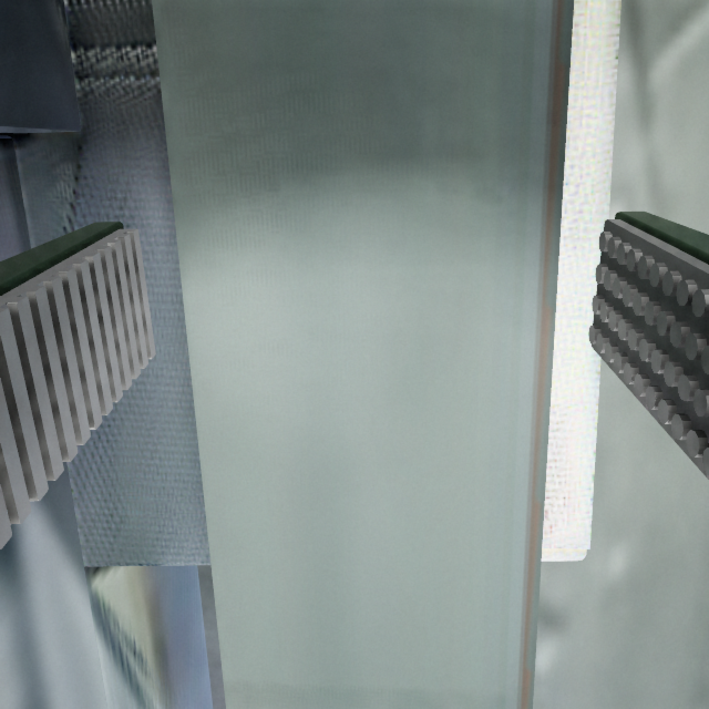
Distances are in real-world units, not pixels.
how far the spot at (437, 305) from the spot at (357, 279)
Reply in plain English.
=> Straight-line distance, the spot at (437, 305) to the spot at (357, 279): 1.4 cm.
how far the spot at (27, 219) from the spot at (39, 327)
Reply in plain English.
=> Straight-line distance, the spot at (27, 219) to the spot at (39, 327): 9.2 cm.
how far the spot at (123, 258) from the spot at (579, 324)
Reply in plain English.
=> Straight-line distance, the spot at (123, 258) to the spot at (579, 324): 9.8 cm.
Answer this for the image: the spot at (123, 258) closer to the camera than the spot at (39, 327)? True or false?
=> False.
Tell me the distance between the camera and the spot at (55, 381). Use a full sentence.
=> In this image, the depth of the spot at (55, 381) is roughly 7.8 cm.
